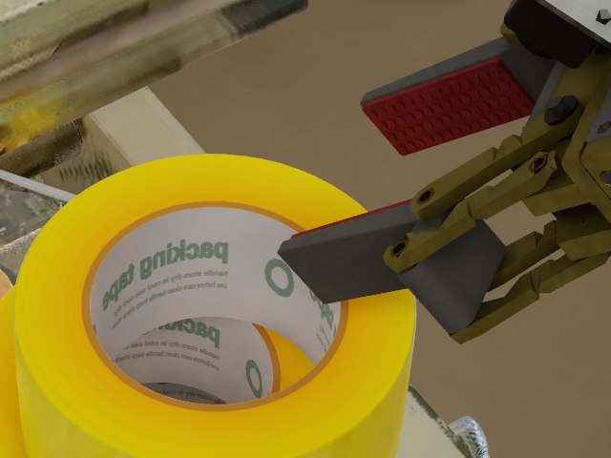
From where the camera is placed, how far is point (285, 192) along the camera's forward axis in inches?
27.45

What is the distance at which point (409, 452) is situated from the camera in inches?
41.52

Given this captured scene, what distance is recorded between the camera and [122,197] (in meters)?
0.693

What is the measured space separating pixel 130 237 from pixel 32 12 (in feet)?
0.804

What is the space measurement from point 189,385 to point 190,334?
2.9 centimetres

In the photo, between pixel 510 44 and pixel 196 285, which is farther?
pixel 196 285

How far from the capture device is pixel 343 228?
0.633 m

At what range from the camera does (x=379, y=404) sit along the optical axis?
647 millimetres

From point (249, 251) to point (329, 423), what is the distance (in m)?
0.085

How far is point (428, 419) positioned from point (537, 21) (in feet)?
1.685

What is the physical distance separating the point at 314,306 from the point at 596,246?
0.145 m

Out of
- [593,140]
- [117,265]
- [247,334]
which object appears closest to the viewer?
[593,140]

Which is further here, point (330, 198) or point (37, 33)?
point (37, 33)

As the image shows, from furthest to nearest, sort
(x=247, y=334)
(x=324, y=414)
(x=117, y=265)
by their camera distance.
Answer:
(x=247, y=334), (x=117, y=265), (x=324, y=414)

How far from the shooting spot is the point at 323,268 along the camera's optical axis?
646 mm

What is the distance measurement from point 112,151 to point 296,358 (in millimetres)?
468

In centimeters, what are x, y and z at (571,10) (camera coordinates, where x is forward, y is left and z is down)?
(56.8, -6.8, -5.6)

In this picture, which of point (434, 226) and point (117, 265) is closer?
point (434, 226)

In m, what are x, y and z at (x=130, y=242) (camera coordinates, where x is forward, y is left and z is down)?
(0.688, 0.054, 0.004)

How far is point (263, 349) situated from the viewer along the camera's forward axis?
0.733 metres

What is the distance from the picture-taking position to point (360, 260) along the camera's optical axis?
63.4 centimetres

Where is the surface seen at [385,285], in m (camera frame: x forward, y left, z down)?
(0.638, -0.023, 0.016)

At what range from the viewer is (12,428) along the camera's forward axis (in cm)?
70.2
